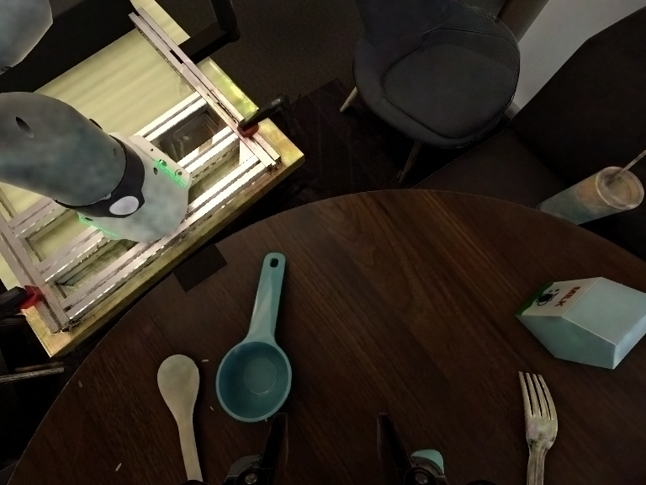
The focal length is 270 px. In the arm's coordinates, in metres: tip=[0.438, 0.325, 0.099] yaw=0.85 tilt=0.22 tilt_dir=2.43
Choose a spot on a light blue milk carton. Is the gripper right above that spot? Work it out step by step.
Light blue milk carton: pixel (579, 336)
Going straight down, the gripper lands at: (328, 374)
Gap right in the image ≈ 0.195 m
Gap up in the image ≈ 0.040 m
Image right, in the arm's axes = (cos(yaw), sin(yaw)) = (cos(0.85), sin(0.85)) = (0.660, 0.751)
Image up, in the arm's axes = (-sin(yaw), cos(yaw)) = (-0.751, 0.660)
Move = gap right × image right + gap up × image up = 0.195 × (0.660, 0.751) + 0.040 × (-0.751, 0.660) = (0.099, 0.173) m
Target = tip + move = (0.438, 0.325) + (0.099, 0.173) = (0.537, 0.498) m
Length of the move = √(0.099² + 0.173²) = 0.199 m
Lined up (within 0.02 m)? 0.199 ≥ 0.02, so no
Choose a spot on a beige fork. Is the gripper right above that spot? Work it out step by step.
Beige fork: pixel (538, 445)
Going straight down, the gripper lands at: (328, 374)
Gap right in the image ≈ 0.179 m
Gap up in the image ≈ -0.053 m
Image right, in the arm's axes = (cos(yaw), sin(yaw)) = (cos(0.85), sin(0.85)) = (0.660, 0.751)
Image up, in the arm's axes = (-sin(yaw), cos(yaw)) = (-0.751, 0.660)
Move = gap right × image right + gap up × image up = 0.179 × (0.660, 0.751) + (-0.053) × (-0.751, 0.660) = (0.158, 0.099) m
Target = tip + move = (0.438, 0.325) + (0.158, 0.099) = (0.596, 0.424) m
Length of the move = √(0.158² + 0.099²) = 0.186 m
Lined up (within 0.02 m)? 0.186 ≥ 0.02, so no
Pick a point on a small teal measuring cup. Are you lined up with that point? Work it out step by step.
Small teal measuring cup: pixel (259, 362)
Going straight down, the gripper lands at: (328, 374)
Gap right in the image ≈ -0.064 m
Gap up in the image ≈ 0.011 m
Image right, in the arm's axes = (cos(yaw), sin(yaw)) = (cos(0.85), sin(0.85)) = (0.660, 0.751)
Image up, in the arm's axes = (-sin(yaw), cos(yaw)) = (-0.751, 0.660)
Move = gap right × image right + gap up × image up = -0.064 × (0.660, 0.751) + 0.011 × (-0.751, 0.660) = (-0.051, -0.041) m
Target = tip + move = (0.438, 0.325) + (-0.051, -0.041) = (0.387, 0.284) m
Length of the move = √((-0.051)² + (-0.041)²) = 0.065 m
Lined up (within 0.02 m)? 0.065 ≥ 0.02, so no
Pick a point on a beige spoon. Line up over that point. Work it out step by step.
Beige spoon: pixel (172, 374)
Going straight down, the gripper lands at: (328, 374)
Gap right in the image ≈ -0.144 m
Gap up in the image ≈ 0.001 m
Image right, in the arm's axes = (cos(yaw), sin(yaw)) = (cos(0.85), sin(0.85)) = (0.660, 0.751)
Image up, in the arm's axes = (-sin(yaw), cos(yaw)) = (-0.751, 0.660)
Move = gap right × image right + gap up × image up = -0.144 × (0.660, 0.751) + 0.001 × (-0.751, 0.660) = (-0.096, -0.107) m
Target = tip + move = (0.438, 0.325) + (-0.096, -0.107) = (0.342, 0.218) m
Length of the move = √((-0.096)² + (-0.107)²) = 0.144 m
Lined up already (within 0.02 m)? 0.144 ≥ 0.02, so no
